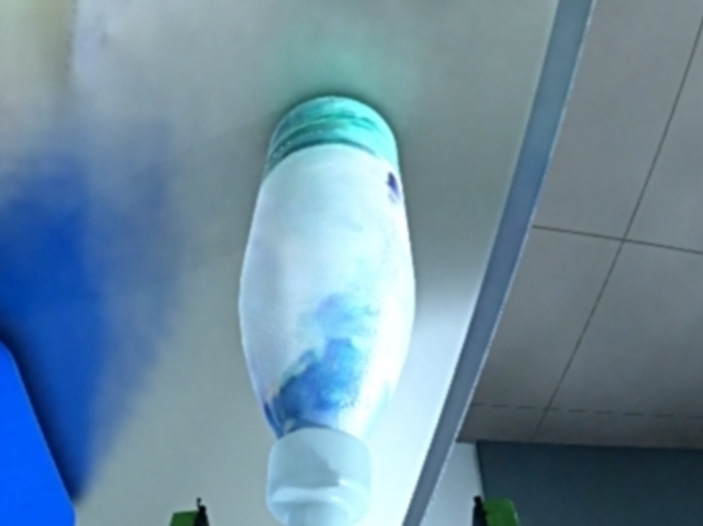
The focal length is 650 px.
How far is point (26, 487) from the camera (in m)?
0.53
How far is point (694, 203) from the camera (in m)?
1.39
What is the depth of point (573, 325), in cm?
166.9
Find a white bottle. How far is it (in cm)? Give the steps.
Location: (352, 232)
Edge pixels: (243, 266), (413, 272)
Size in pixels = sqrt((413 - 243)^2 + (272 - 266)^2) = 170 px
Real size ≈ 7.0 cm
Depth = focal length * real size / size in pixels = 650 * 7.0 / 170 = 26.8 cm
